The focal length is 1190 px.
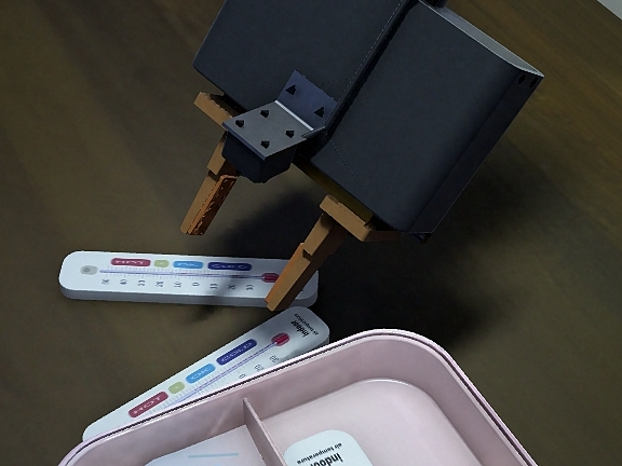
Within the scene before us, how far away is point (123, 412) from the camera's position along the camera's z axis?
1.939ft

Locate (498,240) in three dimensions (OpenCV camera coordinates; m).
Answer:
(0.110, 0.004, 0.701)

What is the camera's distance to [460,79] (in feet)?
1.63

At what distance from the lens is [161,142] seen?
75.7 cm

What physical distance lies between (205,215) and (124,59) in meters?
0.27

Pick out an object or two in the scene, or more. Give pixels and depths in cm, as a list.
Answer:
- white thermometer (170,282): 65.7 cm
- pink medical kit (222,388): 44.6 cm

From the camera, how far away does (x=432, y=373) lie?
18.38 inches

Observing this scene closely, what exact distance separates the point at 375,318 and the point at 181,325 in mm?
106

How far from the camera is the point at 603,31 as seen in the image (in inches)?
33.90

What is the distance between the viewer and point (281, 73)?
0.54 meters

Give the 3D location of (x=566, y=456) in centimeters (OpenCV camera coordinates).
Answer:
(12.7, 11.1, 59.0)

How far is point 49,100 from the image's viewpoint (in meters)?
0.79

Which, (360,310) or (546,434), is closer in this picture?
(546,434)

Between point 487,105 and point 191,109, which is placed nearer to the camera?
point 487,105

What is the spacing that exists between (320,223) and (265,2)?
0.10 metres

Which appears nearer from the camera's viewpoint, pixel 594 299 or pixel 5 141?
pixel 594 299

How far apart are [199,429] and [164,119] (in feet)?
1.19

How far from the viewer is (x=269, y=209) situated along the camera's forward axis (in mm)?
714
